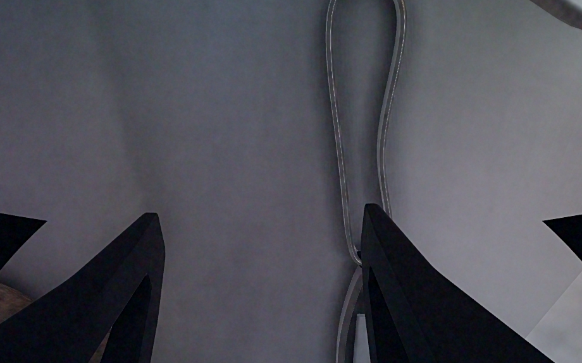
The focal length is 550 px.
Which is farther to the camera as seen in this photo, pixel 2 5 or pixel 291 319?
pixel 291 319

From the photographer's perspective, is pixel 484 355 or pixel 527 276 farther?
pixel 527 276

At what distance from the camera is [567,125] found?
17.9 cm

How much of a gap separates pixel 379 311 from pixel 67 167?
0.121 meters

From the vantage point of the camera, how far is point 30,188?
0.621ft

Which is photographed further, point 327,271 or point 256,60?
point 327,271

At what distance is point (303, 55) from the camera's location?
0.174 metres

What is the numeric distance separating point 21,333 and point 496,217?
15.4cm

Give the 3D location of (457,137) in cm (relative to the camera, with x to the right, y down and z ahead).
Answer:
(5.5, -1.4, 18.1)

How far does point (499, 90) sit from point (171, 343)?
0.146 m

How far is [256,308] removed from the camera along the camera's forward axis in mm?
202

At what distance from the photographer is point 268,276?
0.650ft

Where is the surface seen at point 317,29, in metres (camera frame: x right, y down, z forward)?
(0.008, -0.047, 0.172)

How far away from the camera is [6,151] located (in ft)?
0.608

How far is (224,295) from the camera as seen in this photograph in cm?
20.1

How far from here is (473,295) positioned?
0.653ft

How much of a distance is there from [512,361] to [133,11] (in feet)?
0.481

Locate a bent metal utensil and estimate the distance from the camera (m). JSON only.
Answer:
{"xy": [341, 348], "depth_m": 0.196}
